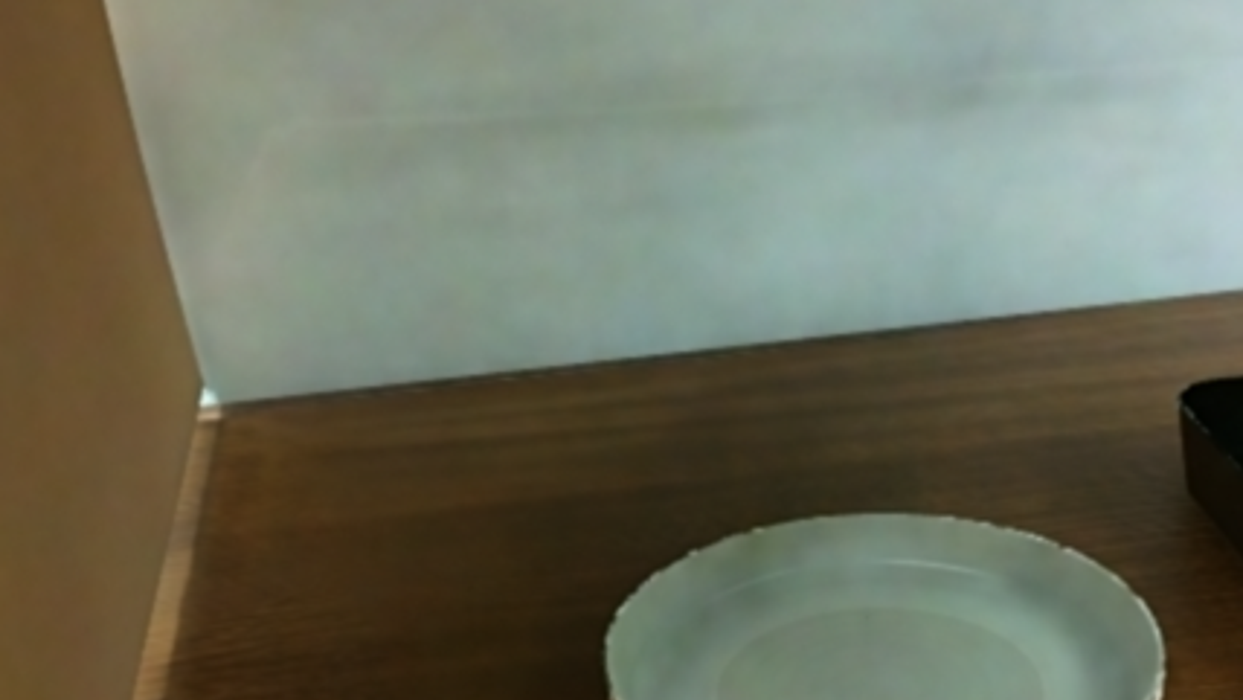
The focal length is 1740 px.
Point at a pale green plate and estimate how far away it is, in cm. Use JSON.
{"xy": [837, 652], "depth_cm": 61.3}
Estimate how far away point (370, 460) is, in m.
0.812
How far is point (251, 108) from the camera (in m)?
0.815
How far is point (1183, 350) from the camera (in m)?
0.873
